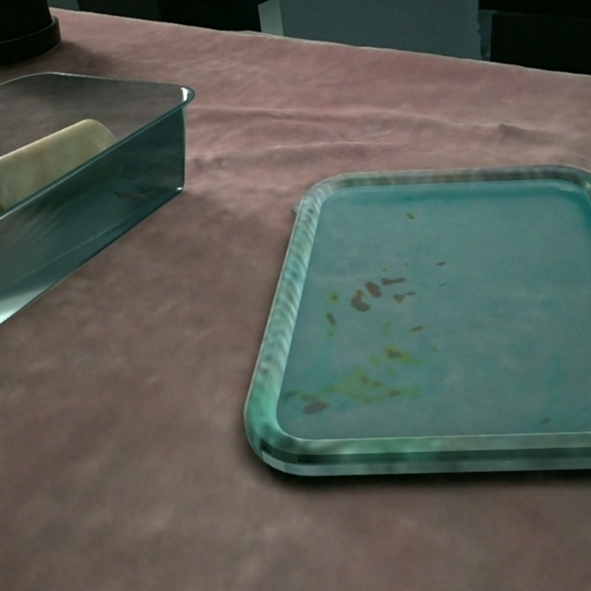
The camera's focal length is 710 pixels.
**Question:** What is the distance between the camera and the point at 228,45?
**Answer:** Roughly 49.4 centimeters.

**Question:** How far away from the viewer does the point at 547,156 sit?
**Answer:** Roughly 30.4 centimeters.

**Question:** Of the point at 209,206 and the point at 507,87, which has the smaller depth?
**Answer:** The point at 209,206.

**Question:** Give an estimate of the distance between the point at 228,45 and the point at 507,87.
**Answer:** Roughly 20.9 centimeters.

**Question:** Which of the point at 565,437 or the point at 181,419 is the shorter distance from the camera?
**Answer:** The point at 565,437.

